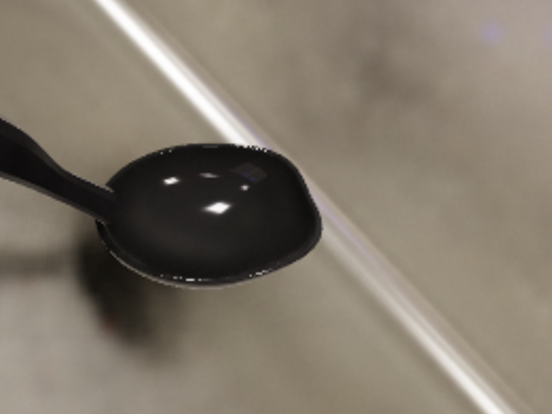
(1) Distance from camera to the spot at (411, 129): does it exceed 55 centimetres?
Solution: No
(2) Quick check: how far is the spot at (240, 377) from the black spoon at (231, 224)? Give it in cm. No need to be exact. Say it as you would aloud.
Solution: Five centimetres
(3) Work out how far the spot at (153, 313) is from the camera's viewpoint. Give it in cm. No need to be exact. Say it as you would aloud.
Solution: Seventeen centimetres
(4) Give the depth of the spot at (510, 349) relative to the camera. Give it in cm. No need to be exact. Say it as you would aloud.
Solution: Twenty-seven centimetres
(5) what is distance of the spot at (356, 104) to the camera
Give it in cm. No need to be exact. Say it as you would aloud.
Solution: Twenty-five centimetres
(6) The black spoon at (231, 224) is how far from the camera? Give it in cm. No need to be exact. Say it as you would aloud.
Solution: Nineteen centimetres
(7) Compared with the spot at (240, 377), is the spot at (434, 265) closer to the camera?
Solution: No
